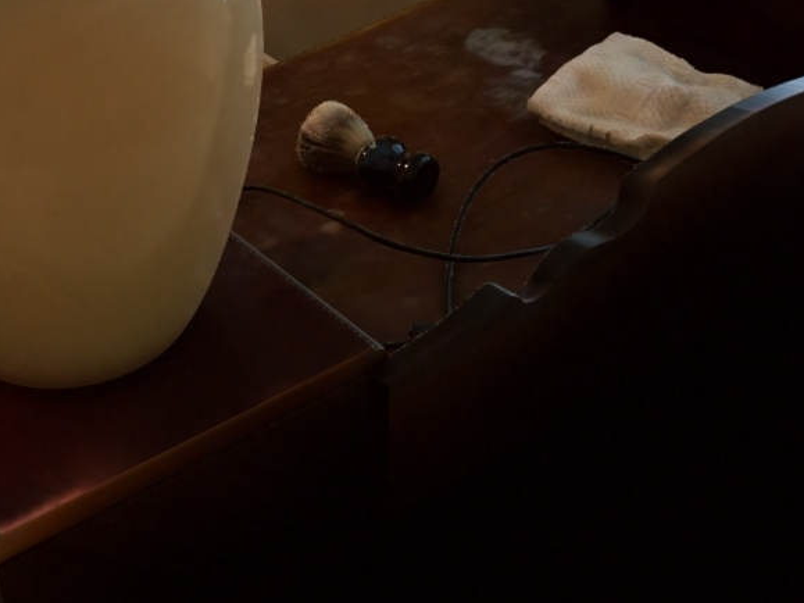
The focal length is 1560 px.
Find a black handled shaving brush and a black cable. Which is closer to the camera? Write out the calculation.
Black handled shaving brush: pixel (339, 139), depth ≈ 113.8 cm
Black cable: pixel (396, 246), depth ≈ 99.7 cm
Comparison: 99.7 < 113.8
Closer: black cable
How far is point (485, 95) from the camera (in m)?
1.234
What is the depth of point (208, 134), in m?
0.702
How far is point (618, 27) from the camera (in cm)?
129.7
